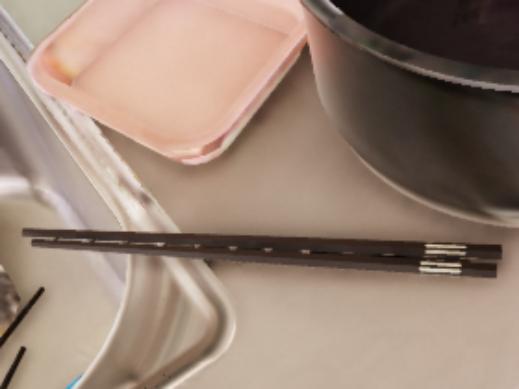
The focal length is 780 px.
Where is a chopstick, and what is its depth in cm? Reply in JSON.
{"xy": [236, 239], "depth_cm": 38.5}
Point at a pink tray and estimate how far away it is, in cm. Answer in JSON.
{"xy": [214, 32], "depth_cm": 48.5}
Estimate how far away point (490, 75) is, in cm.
27.3
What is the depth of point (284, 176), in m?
0.414
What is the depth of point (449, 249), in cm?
36.2
